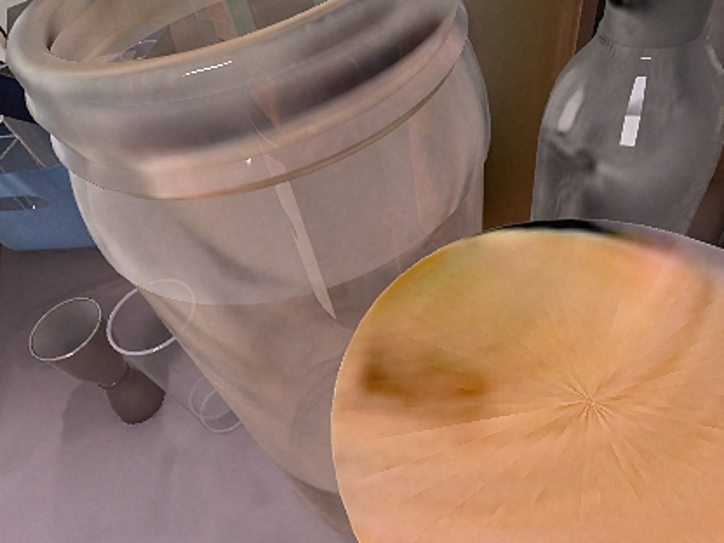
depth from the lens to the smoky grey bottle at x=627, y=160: 183 millimeters.
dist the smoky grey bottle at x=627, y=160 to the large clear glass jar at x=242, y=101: 150 millimeters.
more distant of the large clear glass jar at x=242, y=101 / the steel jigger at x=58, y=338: The steel jigger.
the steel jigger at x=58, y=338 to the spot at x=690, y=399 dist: 310 millimeters.
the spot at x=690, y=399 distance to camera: 85 millimeters.
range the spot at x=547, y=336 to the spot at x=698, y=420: 25 millimeters.
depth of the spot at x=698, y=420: 82 millimeters.
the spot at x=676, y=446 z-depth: 80 millimeters.
